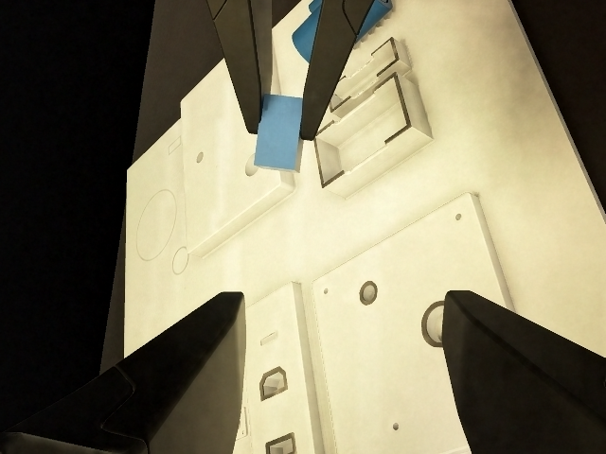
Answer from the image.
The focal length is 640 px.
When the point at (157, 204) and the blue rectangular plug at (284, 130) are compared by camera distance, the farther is the point at (157, 204).
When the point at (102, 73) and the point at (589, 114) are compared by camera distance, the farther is the point at (102, 73).
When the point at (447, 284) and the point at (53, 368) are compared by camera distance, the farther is the point at (53, 368).
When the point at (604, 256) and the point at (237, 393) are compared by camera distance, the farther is the point at (604, 256).
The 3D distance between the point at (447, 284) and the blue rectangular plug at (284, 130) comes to 145mm.
